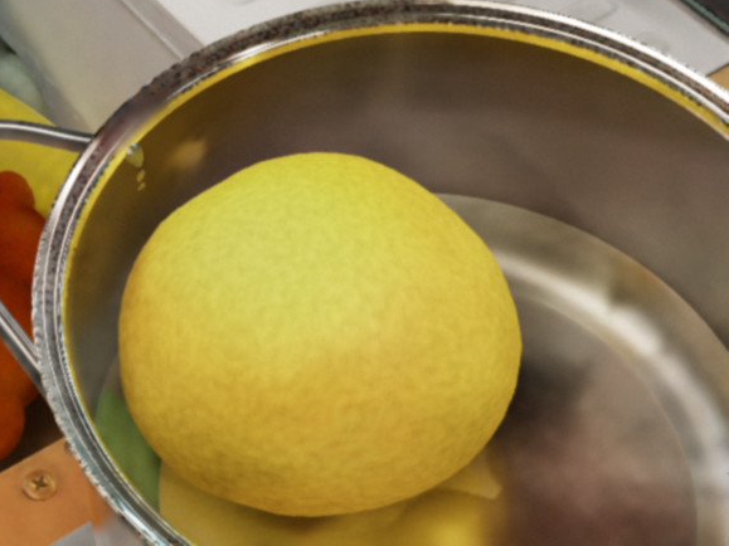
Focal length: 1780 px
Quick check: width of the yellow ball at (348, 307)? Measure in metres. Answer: 0.066 meters
